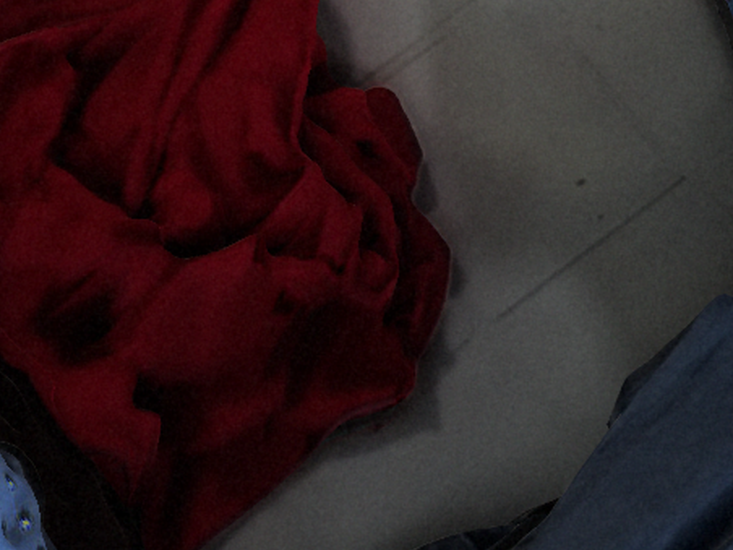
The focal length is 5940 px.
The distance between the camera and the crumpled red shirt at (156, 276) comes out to 1.93 meters.
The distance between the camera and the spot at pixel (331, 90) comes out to 1.98 meters.
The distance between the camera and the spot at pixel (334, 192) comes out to 1.95 meters.
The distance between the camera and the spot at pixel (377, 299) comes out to 1.95 meters.
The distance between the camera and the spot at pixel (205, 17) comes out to 1.97 meters.
